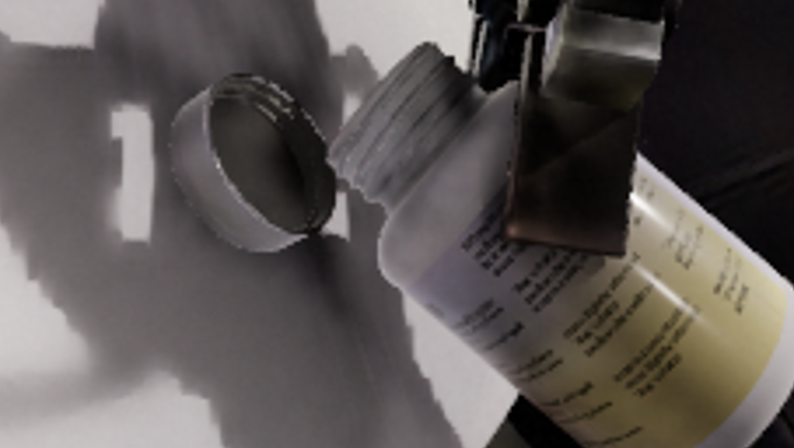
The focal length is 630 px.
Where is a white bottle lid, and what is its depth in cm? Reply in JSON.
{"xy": [271, 159], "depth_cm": 15.4}
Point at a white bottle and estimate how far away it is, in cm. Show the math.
Pixel: (690, 344)
Endpoints: (369, 94), (763, 430)
Size in pixels = sqrt((763 - 369)^2 + (430 - 94)^2) = 518 px
True size ≈ 9.3 cm
Depth = focal length * true size / size in pixels = 630 * 9.3 / 518 = 11.3 cm
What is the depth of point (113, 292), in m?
0.107
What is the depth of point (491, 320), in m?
0.117
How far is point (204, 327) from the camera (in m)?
0.119
